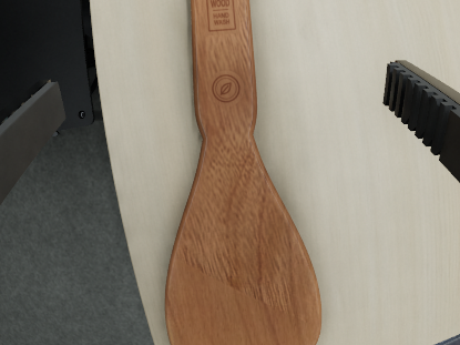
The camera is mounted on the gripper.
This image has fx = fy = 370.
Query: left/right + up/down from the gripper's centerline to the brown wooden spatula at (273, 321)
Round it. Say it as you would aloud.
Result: Two centimetres right, eleven centimetres down.
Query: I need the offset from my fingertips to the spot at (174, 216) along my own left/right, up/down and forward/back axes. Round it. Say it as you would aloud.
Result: Two centimetres left, seven centimetres down, three centimetres forward.
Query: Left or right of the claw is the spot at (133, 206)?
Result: Left.
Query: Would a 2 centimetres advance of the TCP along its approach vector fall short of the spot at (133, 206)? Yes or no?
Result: Yes.
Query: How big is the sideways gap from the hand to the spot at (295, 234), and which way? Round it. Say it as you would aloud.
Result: Three centimetres right.
